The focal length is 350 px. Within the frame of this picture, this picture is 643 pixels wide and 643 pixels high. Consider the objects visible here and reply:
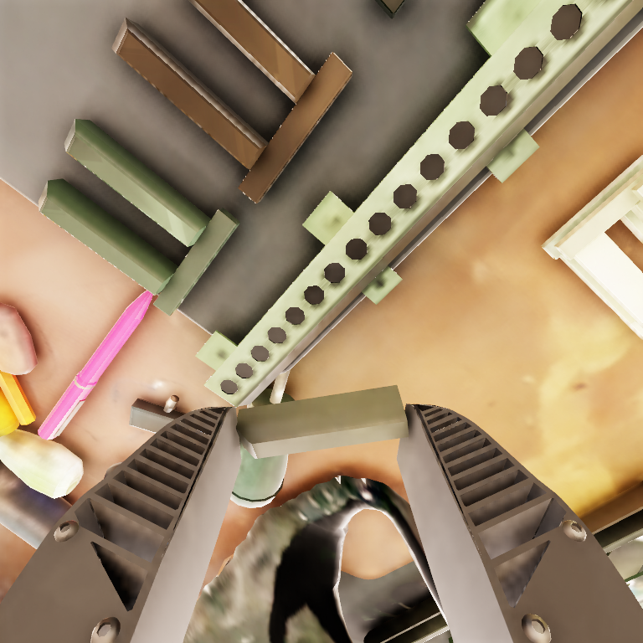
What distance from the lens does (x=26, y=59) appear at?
11.3 centimetres

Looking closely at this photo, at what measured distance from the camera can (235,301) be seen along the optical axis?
0.14 meters

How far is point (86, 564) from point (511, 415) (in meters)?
0.19

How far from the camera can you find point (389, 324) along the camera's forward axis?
0.555ft

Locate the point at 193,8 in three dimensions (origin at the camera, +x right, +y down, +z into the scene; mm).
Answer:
(-37, -92, 104)

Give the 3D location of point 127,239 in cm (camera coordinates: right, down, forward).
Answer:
(-7.0, -3.0, 12.9)

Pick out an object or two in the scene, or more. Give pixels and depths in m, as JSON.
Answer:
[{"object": "green perforated bar", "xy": [497, 115], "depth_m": 0.102}, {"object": "pink pen", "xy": [111, 342], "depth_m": 0.174}]

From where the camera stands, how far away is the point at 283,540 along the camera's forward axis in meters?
0.22

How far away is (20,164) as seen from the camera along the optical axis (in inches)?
4.99

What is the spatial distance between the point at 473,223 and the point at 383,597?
10.77 inches

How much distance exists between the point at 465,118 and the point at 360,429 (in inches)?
3.72

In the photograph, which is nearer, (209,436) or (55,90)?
(209,436)

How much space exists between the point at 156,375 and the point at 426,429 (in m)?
0.15

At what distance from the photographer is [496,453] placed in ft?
0.28

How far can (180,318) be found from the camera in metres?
0.18

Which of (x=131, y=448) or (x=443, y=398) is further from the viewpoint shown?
(x=131, y=448)

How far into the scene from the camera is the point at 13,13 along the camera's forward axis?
108 mm

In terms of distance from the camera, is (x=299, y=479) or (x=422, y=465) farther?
(x=299, y=479)
